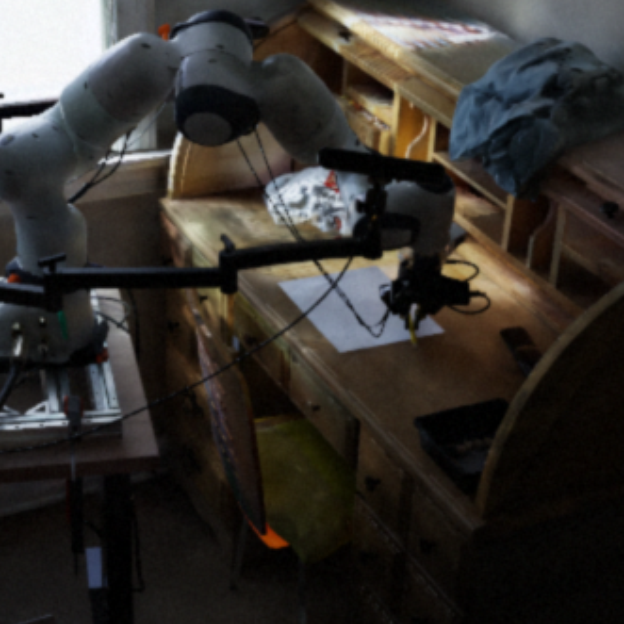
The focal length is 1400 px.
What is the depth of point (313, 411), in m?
2.509
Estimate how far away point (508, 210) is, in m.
2.466
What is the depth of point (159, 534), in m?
3.253
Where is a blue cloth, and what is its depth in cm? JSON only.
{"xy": [521, 129], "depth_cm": 223.2}
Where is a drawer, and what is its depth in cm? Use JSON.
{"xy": [385, 553], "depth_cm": 238.1}
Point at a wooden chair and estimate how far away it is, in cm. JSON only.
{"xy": [230, 391], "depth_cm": 241.2}
